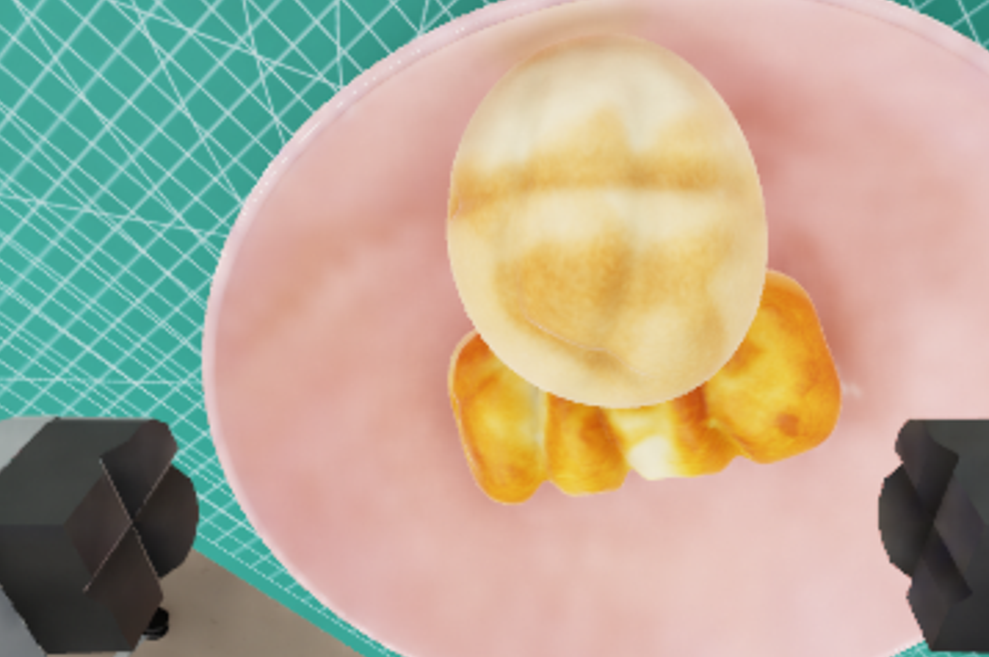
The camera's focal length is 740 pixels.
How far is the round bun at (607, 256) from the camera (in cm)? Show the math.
Physical size: about 7.9 cm
Edges: (607, 33), (607, 405)
Size in pixels = 405 - 33 = 372 px
Distance = focal length * physical size / size in pixels = 740 * 7.9 / 372 = 15.7 cm
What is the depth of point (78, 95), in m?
0.217
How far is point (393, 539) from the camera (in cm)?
22.4
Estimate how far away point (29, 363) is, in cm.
27.1
